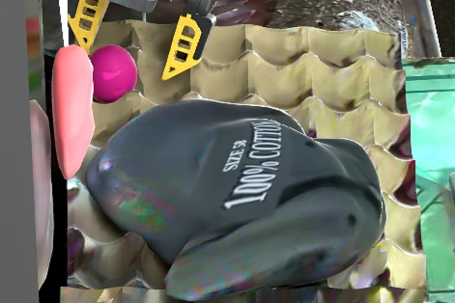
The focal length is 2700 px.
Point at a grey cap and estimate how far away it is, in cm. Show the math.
Location: (270, 213)
Edges: (105, 213), (376, 171)
Apparent span = sqrt((376 - 105)^2 + (213 - 171)^2) = 274 px
Actual span ≈ 21.6 cm
Distance from the camera = focal length * actual span / apparent span = 2700 * 21.6 / 274 = 212.8 cm
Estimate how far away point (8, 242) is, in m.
1.027
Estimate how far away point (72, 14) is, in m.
2.193
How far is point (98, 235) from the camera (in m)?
2.125
